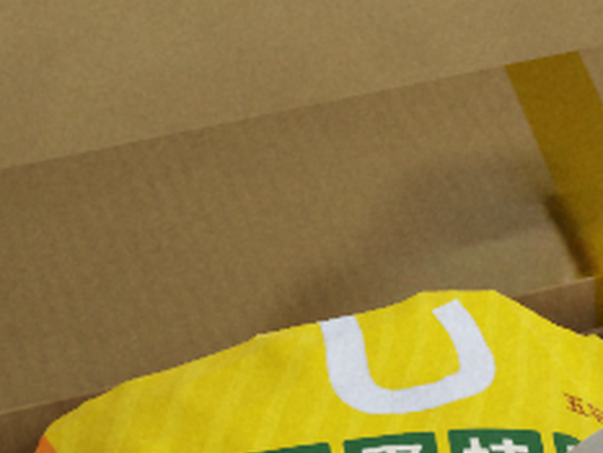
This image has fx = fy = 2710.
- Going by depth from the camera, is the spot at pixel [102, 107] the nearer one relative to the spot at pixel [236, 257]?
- No.
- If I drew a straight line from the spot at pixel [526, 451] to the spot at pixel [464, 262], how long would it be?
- Around 14.5 cm.
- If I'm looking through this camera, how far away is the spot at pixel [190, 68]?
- Around 106.3 cm.
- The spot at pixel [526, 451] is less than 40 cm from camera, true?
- No.
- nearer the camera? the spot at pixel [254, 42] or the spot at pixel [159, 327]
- The spot at pixel [159, 327].
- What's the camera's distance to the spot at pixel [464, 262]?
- Around 88.6 cm.
